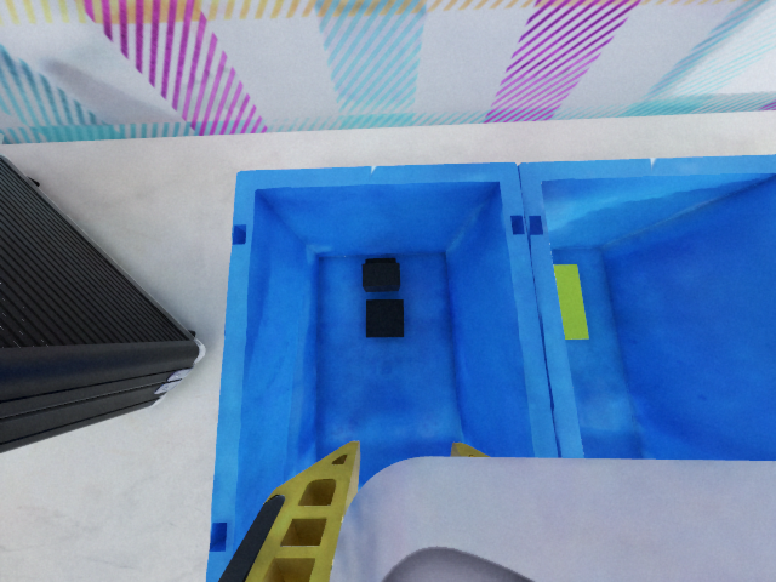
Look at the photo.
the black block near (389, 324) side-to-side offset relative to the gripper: Left 6 mm
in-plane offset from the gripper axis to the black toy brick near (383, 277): Left 11 mm, then up 38 mm
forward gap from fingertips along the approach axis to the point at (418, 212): 96 mm
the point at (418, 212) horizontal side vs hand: Right
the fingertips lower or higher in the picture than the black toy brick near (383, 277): Lower
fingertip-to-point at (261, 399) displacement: Left 74 mm, then up 6 mm, then forward 21 mm
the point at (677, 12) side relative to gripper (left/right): Right
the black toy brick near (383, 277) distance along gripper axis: 117 mm
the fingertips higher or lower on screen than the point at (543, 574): Higher
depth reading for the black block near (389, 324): 200 mm
